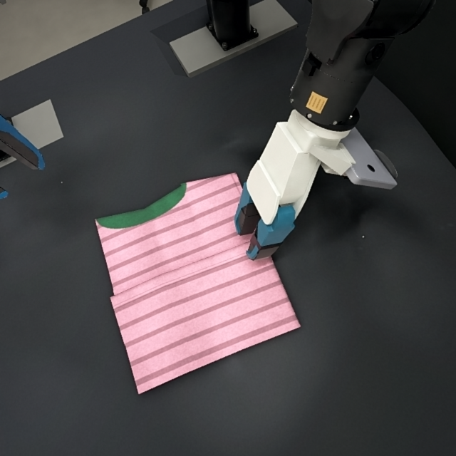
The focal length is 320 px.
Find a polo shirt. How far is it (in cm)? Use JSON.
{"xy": [164, 274], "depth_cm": 47.1}
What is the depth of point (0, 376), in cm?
47.6
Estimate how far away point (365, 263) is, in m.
0.461
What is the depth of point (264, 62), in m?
0.606
